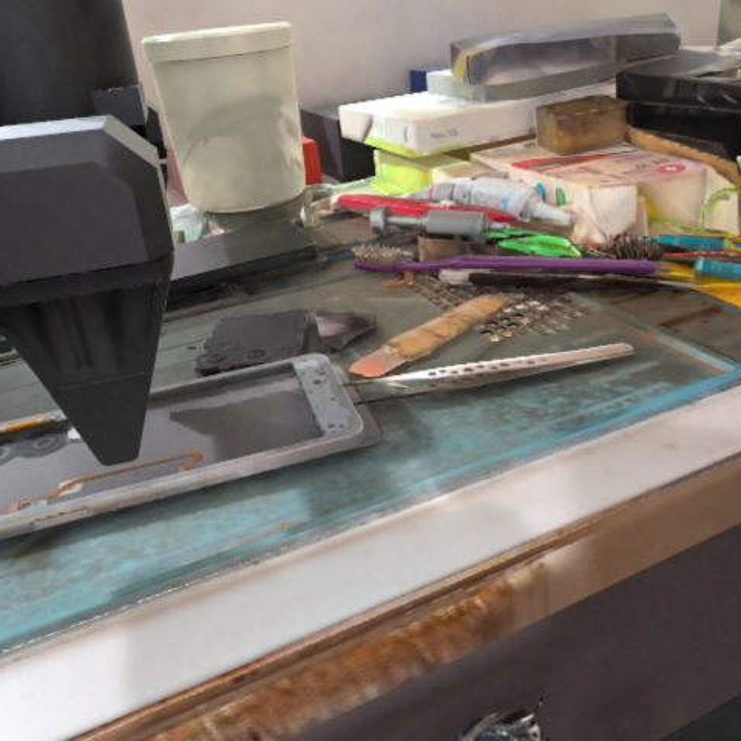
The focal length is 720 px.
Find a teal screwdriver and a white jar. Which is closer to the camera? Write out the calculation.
Teal screwdriver: at (723, 270), depth ≈ 36.9 cm
White jar: at (255, 104), depth ≈ 45.7 cm
Compare the depths: 36.9 < 45.7
Closer: teal screwdriver
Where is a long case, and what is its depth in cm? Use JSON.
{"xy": [650, 33], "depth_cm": 55.0}
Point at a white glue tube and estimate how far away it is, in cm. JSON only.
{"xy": [496, 187], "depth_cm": 44.1}
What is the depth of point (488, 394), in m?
0.298
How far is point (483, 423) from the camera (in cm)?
27.9
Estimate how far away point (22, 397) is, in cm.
33.4
